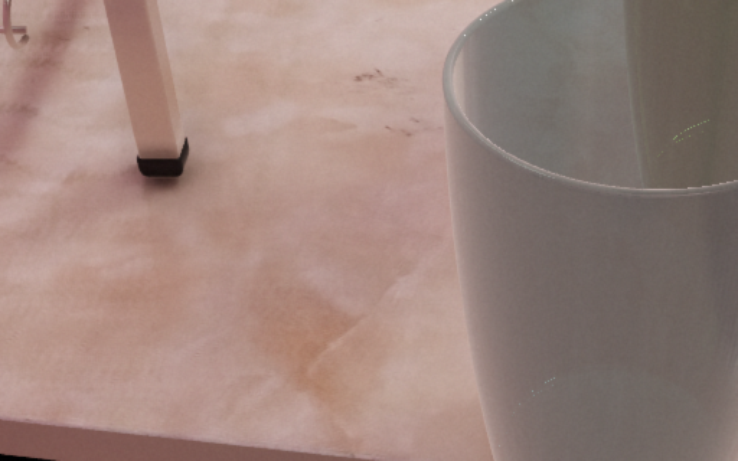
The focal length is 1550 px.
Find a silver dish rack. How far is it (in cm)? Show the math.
Pixel: (153, 136)
Endpoints: (124, 92), (172, 82)
Span in pixels = √((172 − 124)² + (92 − 82)²) = 49 px
Actual span ≈ 1.5 cm
Depth = focal length × actual span ÷ span in pixels = 1550 × 1.5 ÷ 49 = 47.4 cm
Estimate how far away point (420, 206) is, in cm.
46.2
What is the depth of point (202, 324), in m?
0.425
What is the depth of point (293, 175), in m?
0.477
